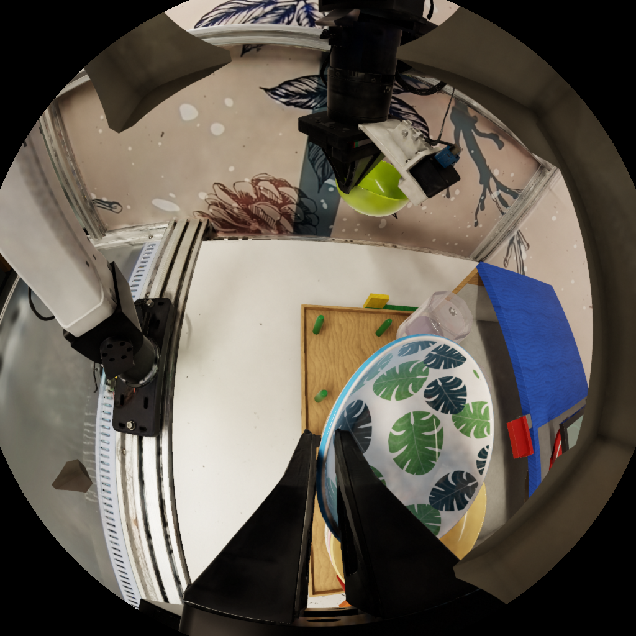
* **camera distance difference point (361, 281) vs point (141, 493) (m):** 0.223
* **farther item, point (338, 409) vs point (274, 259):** point (274, 259)
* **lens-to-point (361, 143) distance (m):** 0.168
